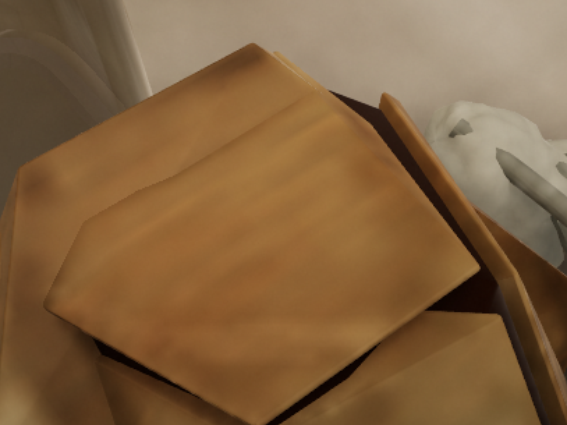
Query: Length of the straight line joining the spot at pixel (x=449, y=346) and the spot at pixel (x=453, y=131)? (in metres) Number only.
Result: 0.046
Query: If I'm looking through this camera, how far away is the spot at pixel (x=99, y=421)? (in metres) Number only.
Result: 0.068
Query: Compute the depth of the spot at pixel (x=330, y=53) in camera coordinates. (in metres) Number only.
Result: 0.141
Query: Which one is closer to the lens, the spot at pixel (x=84, y=181) or the spot at pixel (x=318, y=71), in this image?
Result: spot at pixel (x=84, y=181)
Query: Estimate the camera's range to the spot at pixel (x=134, y=113). (in metres) Number only.
Result: 0.075
Query: Which is farther out, the spot at pixel (x=449, y=346) or the spot at pixel (x=453, y=131)?
Result: spot at pixel (x=453, y=131)
